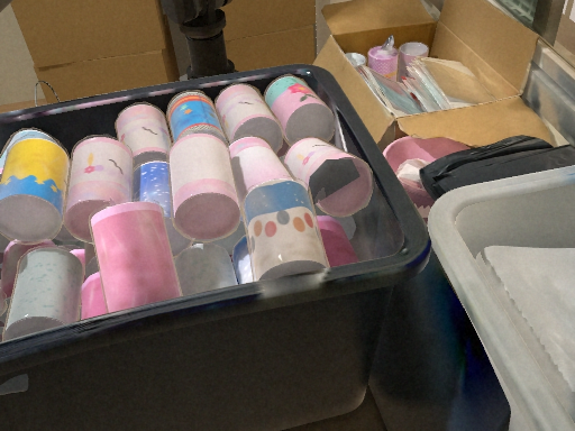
What's the grasp width for the pastel cylindrical container at (194, 166)? A rough figure will do.
Answer: 7 centimeters
Length of the pastel cylindrical container at (194, 166) (longest side)? A rough figure will do.
Answer: 13 centimeters
Calculate the distance from the pink cylindrical container at (139, 239) to the pastel cylindrical container at (194, 166). A rough figure will do.
Answer: 11 centimeters
Which is nearer to us in this shot, the dotted cylindrical container at (297, 246) or the pastel cylindrical container at (194, 166)?
Answer: the dotted cylindrical container
What's the distance to the pink cylindrical container at (139, 239) from the camera position? A rough figure will do.
Answer: 55 centimeters
